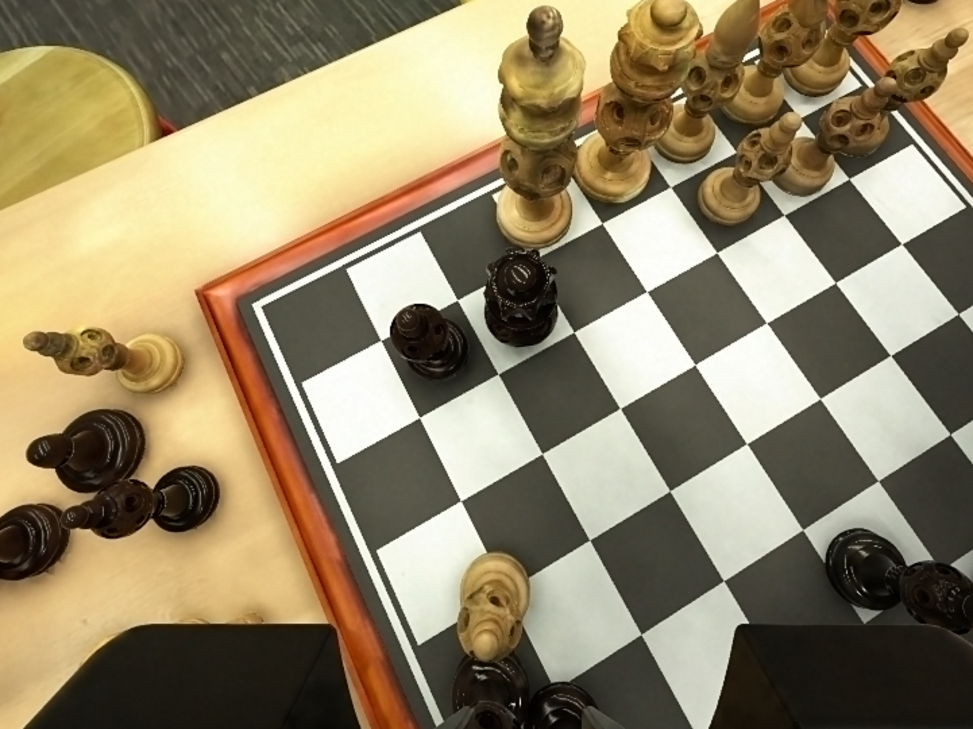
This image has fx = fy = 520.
Counting only the direction the gripper points, the surface at (x=107, y=439) is ahead of the jaw tips by 11.1 cm.
The end effector points straight at the surface at (x=107, y=439) after shifting 18.9 cm left and 2.1 cm up.
Moving straight along its axis, the tool tip reaches the level of the surface at (x=640, y=51) after 7.1 cm.
The lateral shift required before the jaws line up with the surface at (x=640, y=51) is 3.6 cm right.
